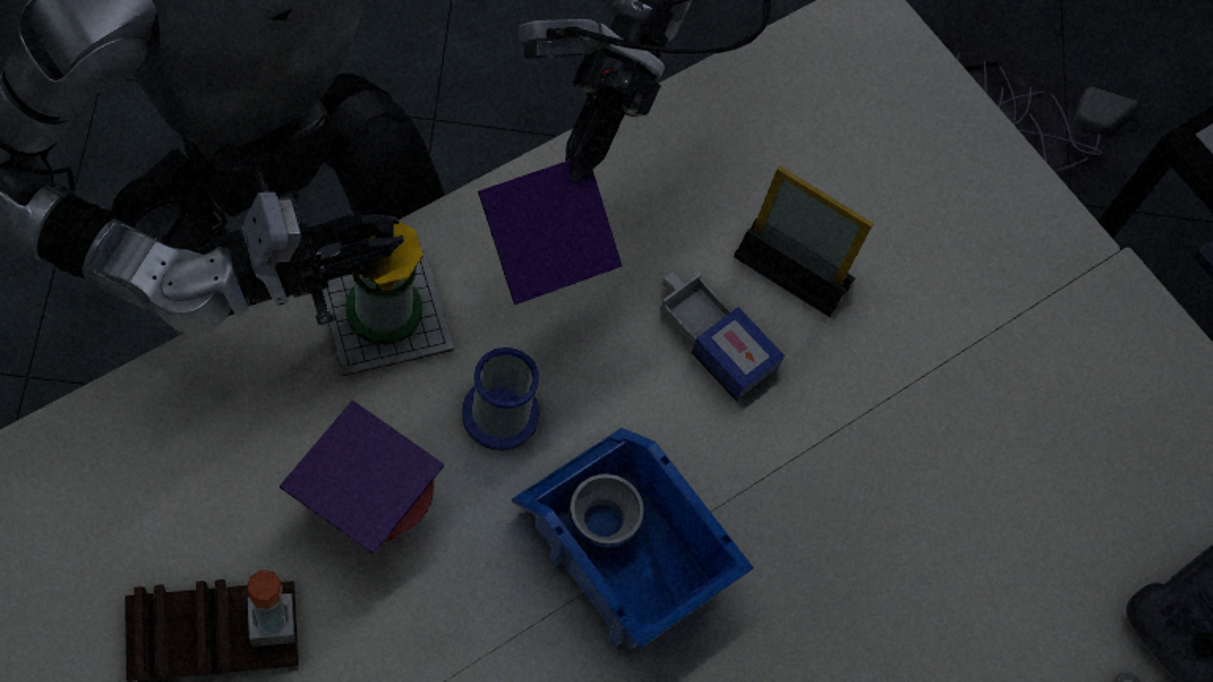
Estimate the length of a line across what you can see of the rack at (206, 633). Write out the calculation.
Real size ≈ 14.4 cm
Edge pixels: (124, 635), (296, 620)
Size in pixels = √((296 - 124)² + (635 - 620)²) = 173 px
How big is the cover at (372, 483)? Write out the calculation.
Real size ≈ 9.8 cm
Edge pixels: (315, 443), (409, 509)
Size in pixels = √((409 - 315)² + (509 - 443)²) = 115 px
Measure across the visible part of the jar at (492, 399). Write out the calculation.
Real size ≈ 6.6 cm
Edge pixels: (464, 399), (536, 399)
Size in pixels = 536 - 464 = 72 px
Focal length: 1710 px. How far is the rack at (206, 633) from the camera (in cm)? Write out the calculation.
Distance from the camera = focal length × real size / size in pixels = 1710 × 14.4 / 173 = 142.3 cm
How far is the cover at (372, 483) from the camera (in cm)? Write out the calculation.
Distance from the camera = focal length × real size / size in pixels = 1710 × 9.8 / 115 = 145.7 cm
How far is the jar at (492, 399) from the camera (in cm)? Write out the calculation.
Distance from the camera = focal length × real size / size in pixels = 1710 × 6.6 / 72 = 156.8 cm
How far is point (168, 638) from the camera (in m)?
1.43
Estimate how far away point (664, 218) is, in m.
1.67
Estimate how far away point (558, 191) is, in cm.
140.7
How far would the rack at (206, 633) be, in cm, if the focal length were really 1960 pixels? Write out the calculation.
Distance from the camera = focal length × real size / size in pixels = 1960 × 14.4 / 173 = 163.1 cm
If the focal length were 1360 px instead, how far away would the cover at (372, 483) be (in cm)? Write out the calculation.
Distance from the camera = focal length × real size / size in pixels = 1360 × 9.8 / 115 = 115.9 cm
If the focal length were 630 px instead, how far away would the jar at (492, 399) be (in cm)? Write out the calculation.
Distance from the camera = focal length × real size / size in pixels = 630 × 6.6 / 72 = 57.8 cm
